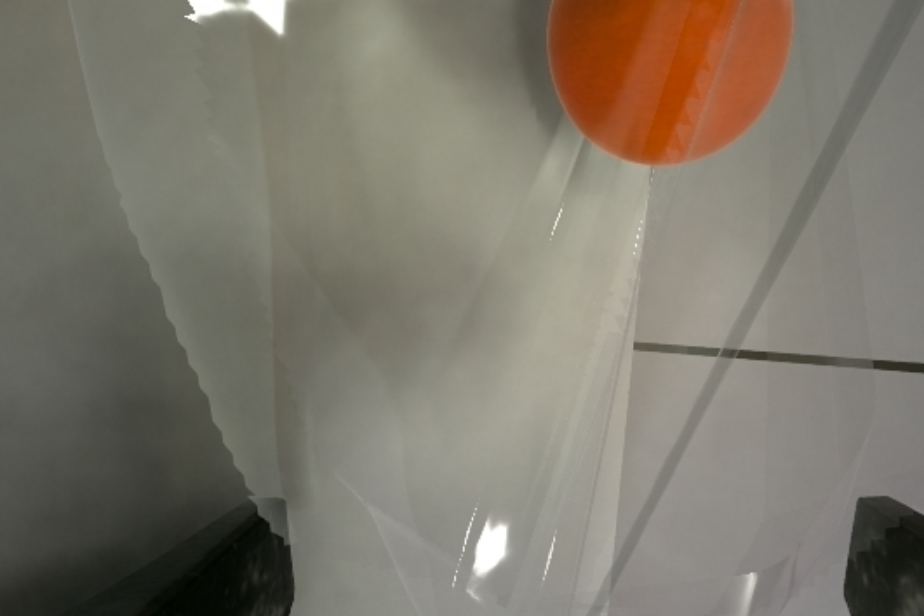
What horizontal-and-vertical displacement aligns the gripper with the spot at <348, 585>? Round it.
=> It needs 0.05 m left and 0.03 m down.
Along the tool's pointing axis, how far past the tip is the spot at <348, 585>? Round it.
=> 0.03 m ahead.
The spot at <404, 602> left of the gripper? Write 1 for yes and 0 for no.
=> 1
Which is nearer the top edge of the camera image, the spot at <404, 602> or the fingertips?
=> The fingertips are nearer the top of the camera image than the spot at <404, 602>.
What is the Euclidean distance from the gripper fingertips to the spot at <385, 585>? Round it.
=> 0.07 m from the fingertips.
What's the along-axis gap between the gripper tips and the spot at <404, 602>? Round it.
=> That'd be 0.04 m.
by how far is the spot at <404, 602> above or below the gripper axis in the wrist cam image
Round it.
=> 0.05 m down in the wrist view.
